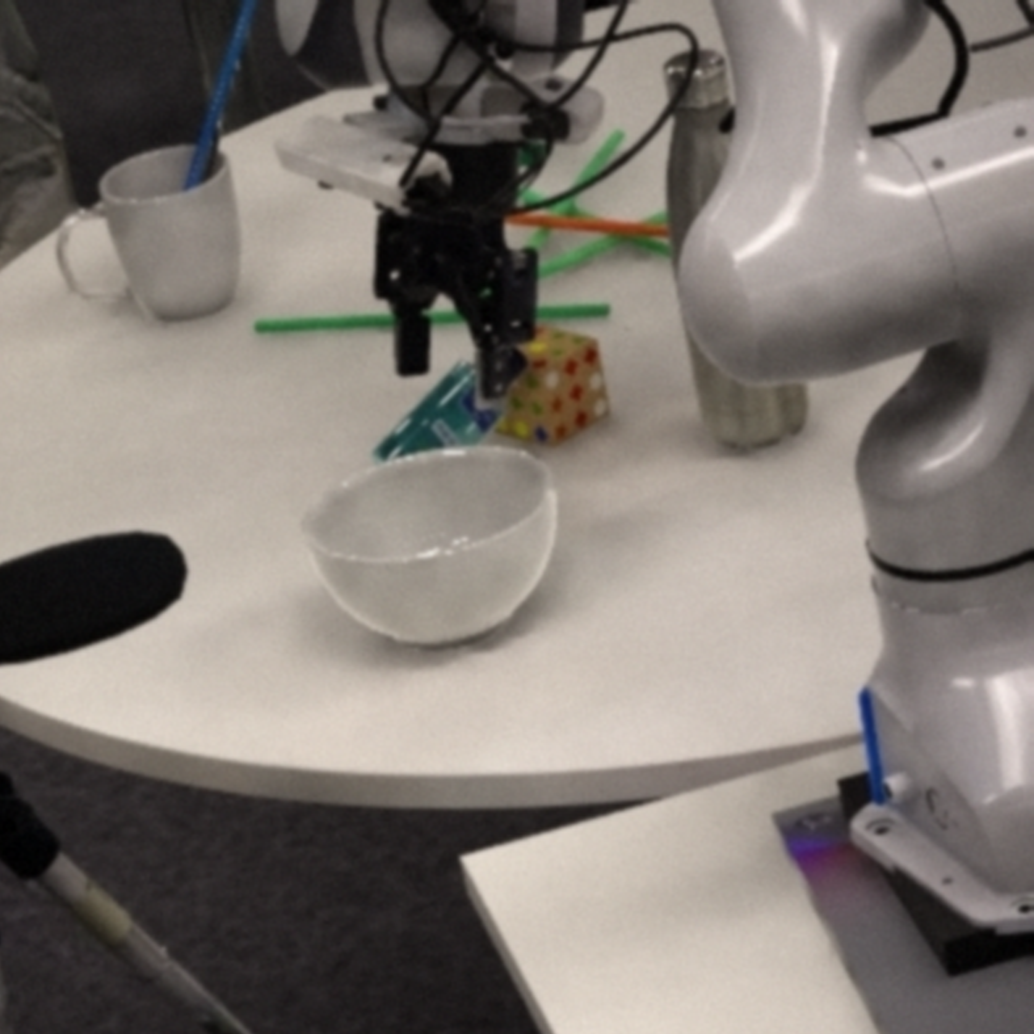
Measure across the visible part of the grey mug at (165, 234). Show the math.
Actual size: about 12.6 cm
Edges: (57, 234), (244, 234)
Apparent size = 244 - 57 = 187 px
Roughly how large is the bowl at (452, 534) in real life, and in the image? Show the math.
Actual size: about 14.4 cm
Edges: (307, 548), (550, 548)
Apparent size = 550 - 307 = 243 px
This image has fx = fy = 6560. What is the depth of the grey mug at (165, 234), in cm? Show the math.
Distance = focal length * actual size / apparent size = 6560 * 12.6 / 187 = 442.0 cm
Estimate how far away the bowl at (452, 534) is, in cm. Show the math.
Distance = focal length * actual size / apparent size = 6560 * 14.4 / 243 = 388.7 cm
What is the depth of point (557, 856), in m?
3.672
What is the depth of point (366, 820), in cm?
534.1
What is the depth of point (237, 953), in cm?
518.5
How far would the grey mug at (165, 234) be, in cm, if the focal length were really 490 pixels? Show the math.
Distance = focal length * actual size / apparent size = 490 * 12.6 / 187 = 33.0 cm
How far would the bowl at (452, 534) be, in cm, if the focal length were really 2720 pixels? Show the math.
Distance = focal length * actual size / apparent size = 2720 * 14.4 / 243 = 161.2 cm
